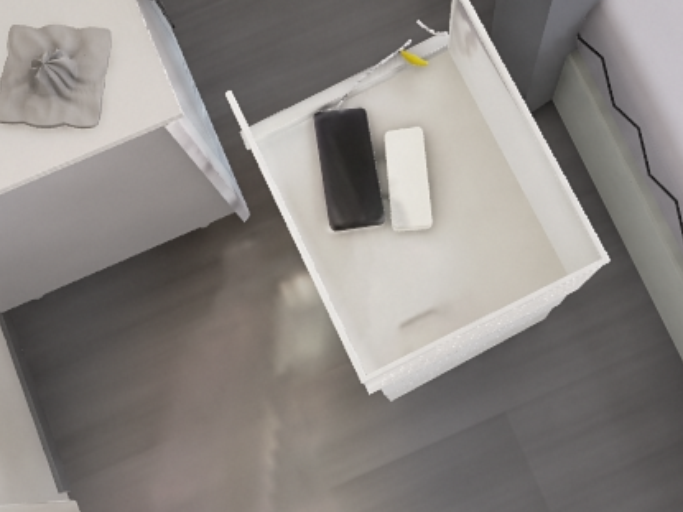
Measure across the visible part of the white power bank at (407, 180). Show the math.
Real span ≈ 14.7 cm
Endpoints: (402, 128), (412, 230)
Span in pixels = √((412 - 402)² + (230 - 128)²) = 102 px
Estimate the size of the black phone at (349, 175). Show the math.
Real span ≈ 17.6 cm
Endpoints: (338, 110), (358, 228)
Span in pixels = √((358 - 338)² + (228 - 110)²) = 120 px
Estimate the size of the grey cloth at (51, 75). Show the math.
Real span ≈ 13.7 cm
Endpoints: (45, 128), (58, 25)
Span in pixels = √((58 - 45)² + (128 - 25)²) = 104 px
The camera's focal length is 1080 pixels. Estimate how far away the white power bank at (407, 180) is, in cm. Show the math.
Depth = focal length · real span / span in pixels = 1080 · 14.7 / 102 = 155.6 cm
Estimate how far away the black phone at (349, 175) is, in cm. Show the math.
Depth = focal length · real span / span in pixels = 1080 · 17.6 / 120 = 158.4 cm
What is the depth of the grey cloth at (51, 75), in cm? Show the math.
Depth = focal length · real span / span in pixels = 1080 · 13.7 / 104 = 142.3 cm
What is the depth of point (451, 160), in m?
1.539
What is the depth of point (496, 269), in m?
1.501
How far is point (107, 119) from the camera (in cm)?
133.1
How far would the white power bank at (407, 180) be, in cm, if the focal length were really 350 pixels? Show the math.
Depth = focal length · real span / span in pixels = 350 · 14.7 / 102 = 50.4 cm
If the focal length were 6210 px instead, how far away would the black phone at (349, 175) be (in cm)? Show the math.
Depth = focal length · real span / span in pixels = 6210 · 17.6 / 120 = 910.8 cm
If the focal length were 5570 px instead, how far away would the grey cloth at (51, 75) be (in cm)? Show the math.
Depth = focal length · real span / span in pixels = 5570 · 13.7 / 104 = 733.7 cm
